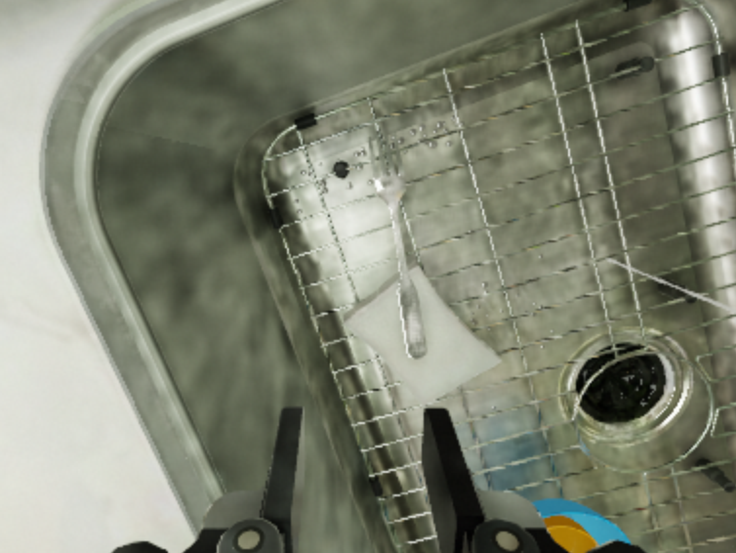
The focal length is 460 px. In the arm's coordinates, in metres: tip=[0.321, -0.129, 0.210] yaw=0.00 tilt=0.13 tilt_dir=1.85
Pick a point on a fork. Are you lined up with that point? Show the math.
Fork: at (395, 182)
Spot straight below the gripper: (357, 246)
Offset right in the picture: about 0.028 m
Offset up in the picture: about 0.058 m
Picture right, in the arm's axes = (cos(yaw), sin(yaw)) = (cos(0.00), sin(0.00)) = (1.000, 0.000)
Picture up, in the arm's axes = (-sin(yaw), cos(yaw)) = (0.000, 1.000)
Move = offset right * picture right + offset up * picture up = 0.028 * (1.000, 0.000) + 0.058 * (0.000, 1.000) = (0.028, 0.058) m
New position = tip + move = (0.321, -0.129) + (0.028, 0.058) = (0.349, -0.071) m
Distance to move = sqrt(0.028^2 + 0.058^2) = 0.064 m
Lined up (within 0.02 m)? 0.064 >= 0.02, so no
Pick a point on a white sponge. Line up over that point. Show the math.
White sponge: at (436, 374)
Spot straight below the gripper: (357, 246)
Offset right in the picture: about 0.065 m
Offset up in the picture: about -0.097 m
Picture right, in the arm's axes = (cos(yaw), sin(yaw)) = (cos(0.00), sin(0.00)) = (1.000, 0.000)
Picture up, in the arm's axes = (-sin(yaw), cos(yaw)) = (0.000, 1.000)
Move = offset right * picture right + offset up * picture up = 0.065 * (1.000, 0.000) + (-0.097) * (0.000, 1.000) = (0.065, -0.097) m
New position = tip + move = (0.321, -0.129) + (0.065, -0.097) = (0.386, -0.226) m
Distance to move = sqrt(0.065^2 + (-0.097)^2) = 0.117 m
Lined up before moving (within 0.02 m)? 0.117 >= 0.02, so no
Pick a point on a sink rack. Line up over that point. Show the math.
Sink rack: at (629, 65)
Spot straight below the gripper: (357, 246)
Offset right in the picture: about 0.206 m
Offset up in the picture: about 0.144 m
Picture right, in the arm's axes = (cos(yaw), sin(yaw)) = (cos(0.00), sin(0.00)) = (1.000, 0.000)
Picture up, in the arm's axes = (-sin(yaw), cos(yaw)) = (0.000, 1.000)
Move = offset right * picture right + offset up * picture up = 0.206 * (1.000, 0.000) + 0.144 * (0.000, 1.000) = (0.206, 0.144) m
New position = tip + move = (0.321, -0.129) + (0.206, 0.144) = (0.527, 0.015) m
Distance to move = sqrt(0.206^2 + 0.144^2) = 0.251 m
Lined up before moving (within 0.02 m)? 0.251 >= 0.02, so no
